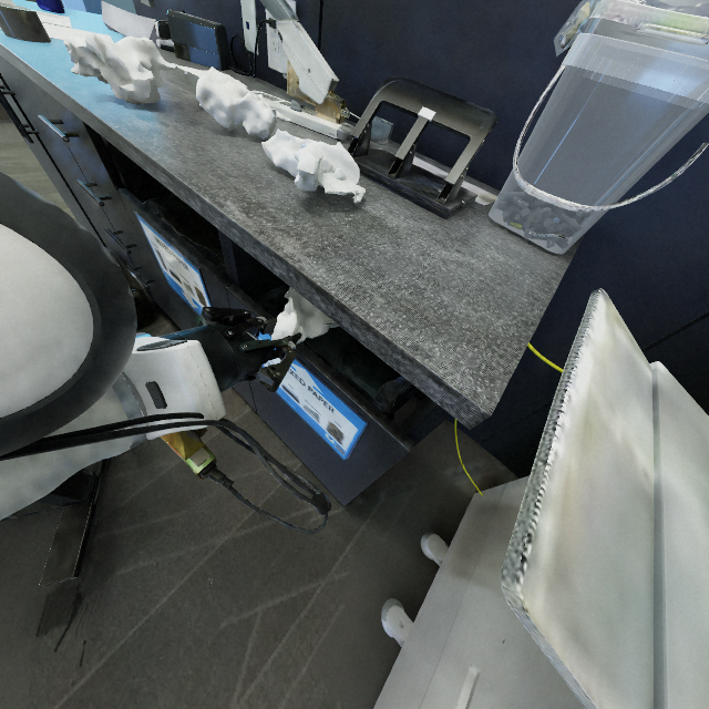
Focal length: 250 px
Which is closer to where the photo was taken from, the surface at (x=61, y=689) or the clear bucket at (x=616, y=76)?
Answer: Going with the clear bucket at (x=616, y=76).
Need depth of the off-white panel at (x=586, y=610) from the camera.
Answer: The off-white panel at (x=586, y=610) sits about 0.105 meters away.
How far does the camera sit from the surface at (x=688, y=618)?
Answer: That's 0.131 meters.
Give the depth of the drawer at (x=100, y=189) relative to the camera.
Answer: Roughly 0.750 meters.
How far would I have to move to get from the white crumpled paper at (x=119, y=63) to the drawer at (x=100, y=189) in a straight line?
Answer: Close to 0.452 meters.
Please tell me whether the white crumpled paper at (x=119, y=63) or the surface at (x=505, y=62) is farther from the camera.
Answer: The farther one is the surface at (x=505, y=62).
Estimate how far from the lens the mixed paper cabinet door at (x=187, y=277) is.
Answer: I'd estimate 0.624 meters.
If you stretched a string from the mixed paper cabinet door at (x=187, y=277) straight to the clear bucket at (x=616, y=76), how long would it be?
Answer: Approximately 0.807 meters.
